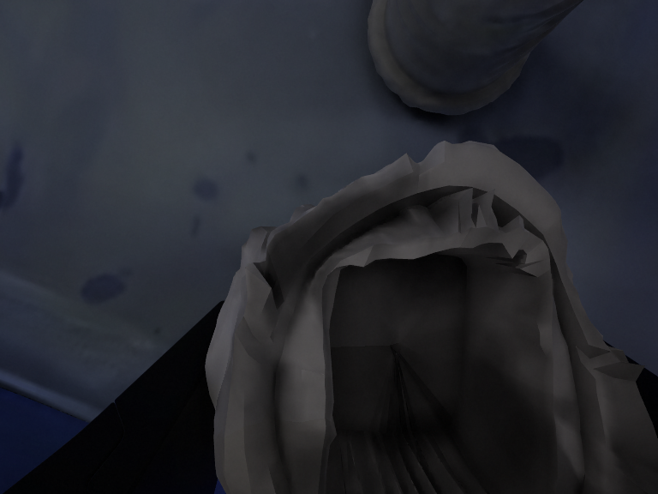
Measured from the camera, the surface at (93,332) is 20.3 cm away.
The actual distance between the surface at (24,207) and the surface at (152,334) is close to 7.5 cm.
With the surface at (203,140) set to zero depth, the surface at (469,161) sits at -14.1 cm.
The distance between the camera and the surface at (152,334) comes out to 20.7 cm.
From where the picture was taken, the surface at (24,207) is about 20.3 cm away.
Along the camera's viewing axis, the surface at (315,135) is 20.9 cm out.
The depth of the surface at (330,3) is 20.9 cm.
